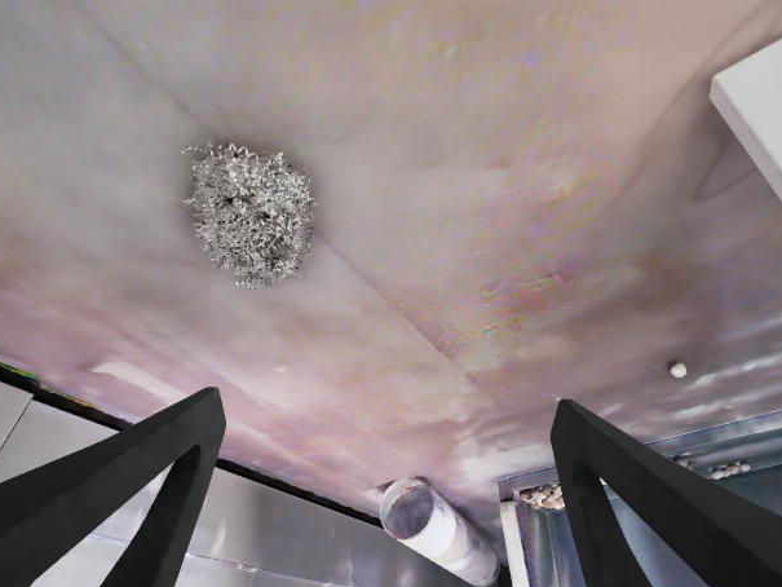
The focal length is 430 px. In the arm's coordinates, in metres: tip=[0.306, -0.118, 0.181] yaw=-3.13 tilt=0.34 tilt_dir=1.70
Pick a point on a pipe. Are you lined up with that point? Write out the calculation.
Pipe: pixel (446, 530)
Where the gripper would land: (387, 180)
Gap right in the image ~ 0.066 m
Gap up in the image ~ -0.392 m
Image right, in the arm's axes = (cos(yaw), sin(yaw)) = (cos(-3.13), sin(-3.13)) = (-1.000, -0.012)
Image up, in the arm's axes = (-sin(yaw), cos(yaw)) = (0.012, -1.000)
Move = gap right * image right + gap up * image up = 0.066 * (-1.000, -0.012) + (-0.392) * (0.012, -1.000) = (-0.071, 0.391) m
Goal = tip + move = (0.306, -0.118) + (-0.071, 0.391) = (0.235, 0.273) m
Length of the move = sqrt((-0.071)**2 + 0.391**2) = 0.397 m
Lined up (within 0.02 m)? 0.397 >= 0.02, so no
